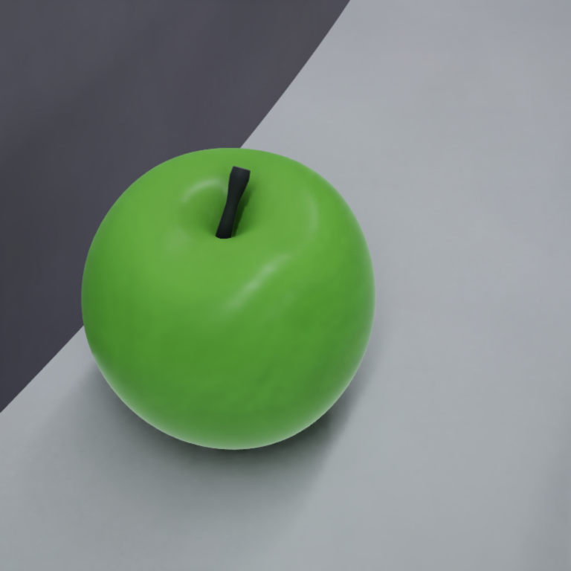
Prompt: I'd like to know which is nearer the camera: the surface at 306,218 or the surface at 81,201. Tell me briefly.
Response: Closer: the surface at 306,218

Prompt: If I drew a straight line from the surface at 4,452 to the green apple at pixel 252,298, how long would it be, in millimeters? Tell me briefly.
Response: Looks like 98 mm.

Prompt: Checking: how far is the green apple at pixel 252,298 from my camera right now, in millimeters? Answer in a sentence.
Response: It's 207 mm away.

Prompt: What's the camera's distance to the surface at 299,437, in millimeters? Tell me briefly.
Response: Roughly 260 mm from the viewpoint.

